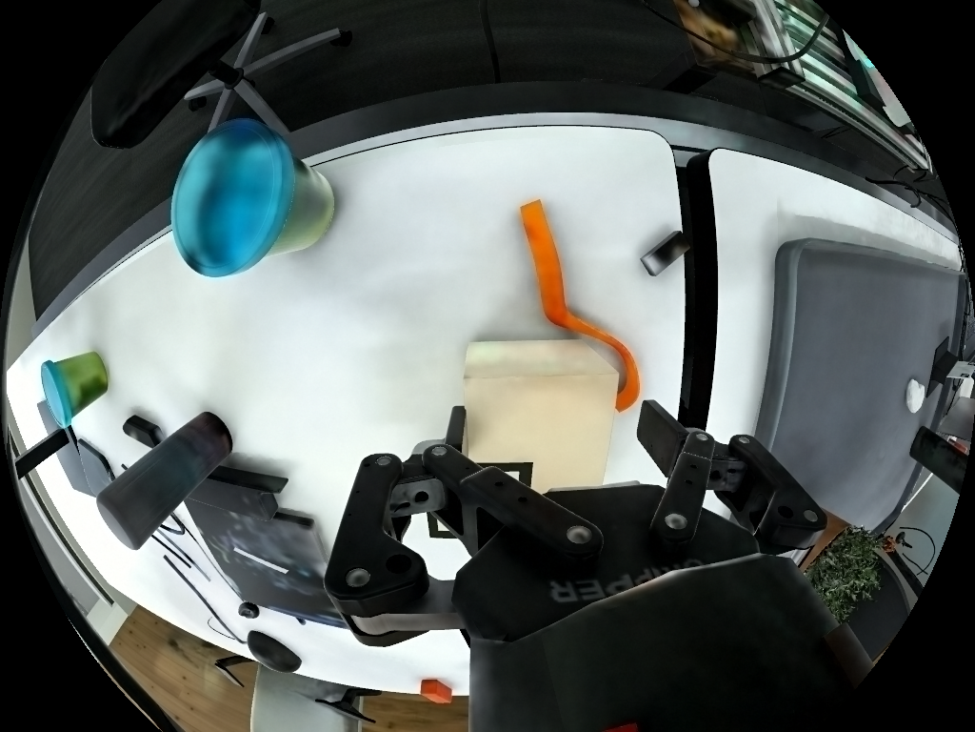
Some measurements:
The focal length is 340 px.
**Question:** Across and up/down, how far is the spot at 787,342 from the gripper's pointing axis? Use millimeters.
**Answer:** The sideways and vertical offset from the gripper's axis to the spot at 787,342 is 177 mm to the right and 36 mm up.

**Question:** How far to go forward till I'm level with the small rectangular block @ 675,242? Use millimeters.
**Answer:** Still 35 mm.

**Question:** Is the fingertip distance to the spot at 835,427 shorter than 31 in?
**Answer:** yes

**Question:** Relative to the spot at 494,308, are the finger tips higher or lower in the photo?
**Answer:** The finger tips are lower in the photo.

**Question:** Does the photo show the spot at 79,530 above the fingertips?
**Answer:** No.

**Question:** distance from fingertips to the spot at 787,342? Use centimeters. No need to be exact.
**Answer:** Something like 18 cm.

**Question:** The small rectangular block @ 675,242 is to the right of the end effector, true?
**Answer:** yes

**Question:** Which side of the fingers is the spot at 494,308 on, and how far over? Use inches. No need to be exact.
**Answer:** For the spot at 494,308: 1 in to the left.

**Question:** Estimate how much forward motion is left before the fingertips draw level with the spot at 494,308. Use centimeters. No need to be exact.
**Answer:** 4 cm or so.

